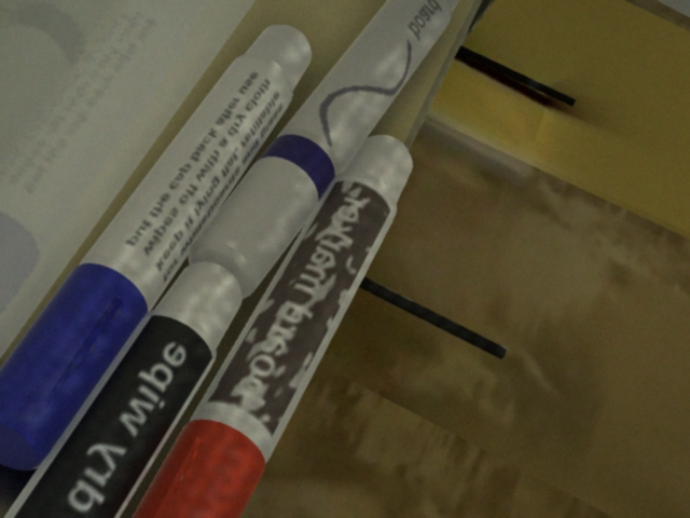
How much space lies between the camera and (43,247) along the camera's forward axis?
9.37 inches

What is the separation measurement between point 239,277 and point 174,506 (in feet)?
0.195

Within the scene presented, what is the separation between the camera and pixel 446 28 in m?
0.360

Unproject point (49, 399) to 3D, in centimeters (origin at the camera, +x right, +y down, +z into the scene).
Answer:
(-5.5, 2.6, 23.0)

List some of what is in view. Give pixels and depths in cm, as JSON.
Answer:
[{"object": "white marker", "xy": [343, 125], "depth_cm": 29.8}, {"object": "red-capped marker", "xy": [341, 245], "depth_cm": 27.4}]

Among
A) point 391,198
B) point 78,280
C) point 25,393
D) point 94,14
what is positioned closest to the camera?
point 94,14

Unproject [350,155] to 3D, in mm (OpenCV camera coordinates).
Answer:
(1, -25, 301)

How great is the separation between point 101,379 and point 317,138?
0.083m

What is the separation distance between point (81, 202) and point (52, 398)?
1.69 inches

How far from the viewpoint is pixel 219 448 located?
0.234m

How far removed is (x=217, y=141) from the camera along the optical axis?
0.281 meters

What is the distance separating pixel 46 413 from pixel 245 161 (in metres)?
0.085

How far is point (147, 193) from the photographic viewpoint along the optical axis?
10.51 inches

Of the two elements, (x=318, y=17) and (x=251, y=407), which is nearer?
(x=251, y=407)

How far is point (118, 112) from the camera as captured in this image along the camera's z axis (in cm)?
24.2

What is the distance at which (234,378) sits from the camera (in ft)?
0.809

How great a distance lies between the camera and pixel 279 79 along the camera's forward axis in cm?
30.1

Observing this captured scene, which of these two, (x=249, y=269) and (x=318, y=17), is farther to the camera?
(x=318, y=17)
